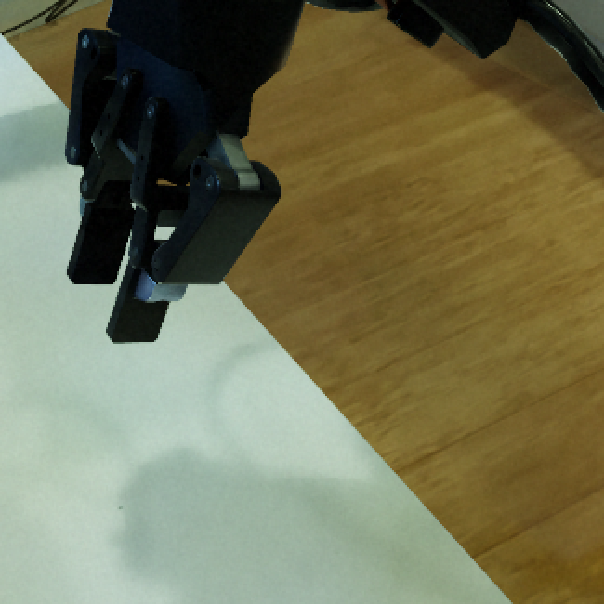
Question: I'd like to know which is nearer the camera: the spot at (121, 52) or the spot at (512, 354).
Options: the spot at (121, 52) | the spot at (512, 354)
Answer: the spot at (121, 52)

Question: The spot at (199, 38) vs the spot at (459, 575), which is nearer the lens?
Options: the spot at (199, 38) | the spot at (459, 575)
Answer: the spot at (199, 38)

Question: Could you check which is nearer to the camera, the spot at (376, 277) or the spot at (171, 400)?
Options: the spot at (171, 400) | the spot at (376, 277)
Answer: the spot at (171, 400)

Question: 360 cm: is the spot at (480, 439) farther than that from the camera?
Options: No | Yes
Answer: No

